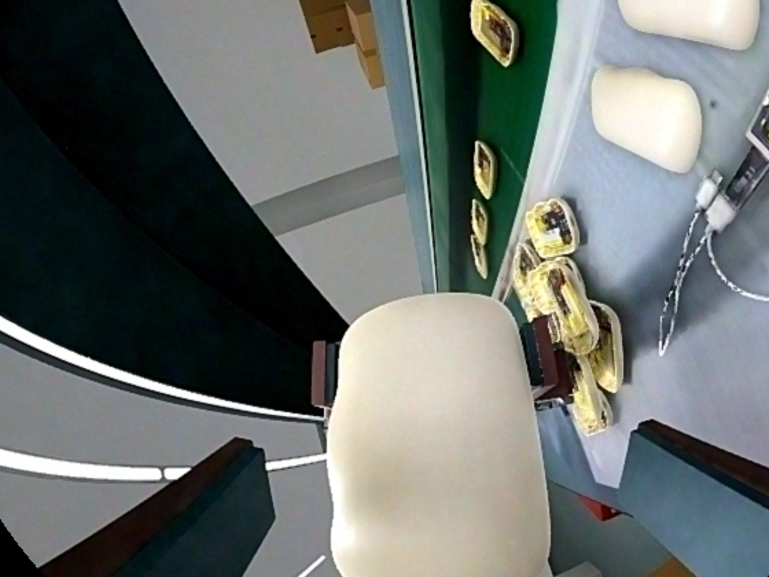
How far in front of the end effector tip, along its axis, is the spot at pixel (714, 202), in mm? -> About 57 mm along the axis.
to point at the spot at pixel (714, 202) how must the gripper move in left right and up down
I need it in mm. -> Move 162 mm right and 82 mm up to align with the spot at pixel (714, 202).
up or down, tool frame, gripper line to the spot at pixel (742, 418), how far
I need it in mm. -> Move 60 mm down.
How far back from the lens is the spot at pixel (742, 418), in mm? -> 126 mm or so.
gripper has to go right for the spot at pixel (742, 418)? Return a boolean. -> true
